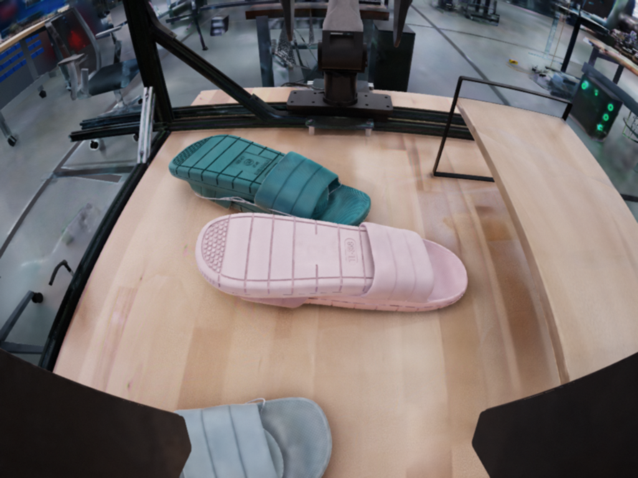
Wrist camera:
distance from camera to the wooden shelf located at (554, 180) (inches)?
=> 11.9 in.
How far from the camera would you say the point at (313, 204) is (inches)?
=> 16.1 in.
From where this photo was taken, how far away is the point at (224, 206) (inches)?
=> 18.0 in.
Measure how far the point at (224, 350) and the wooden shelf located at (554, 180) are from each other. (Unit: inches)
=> 16.3 in.
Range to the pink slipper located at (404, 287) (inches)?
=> 13.0 in.
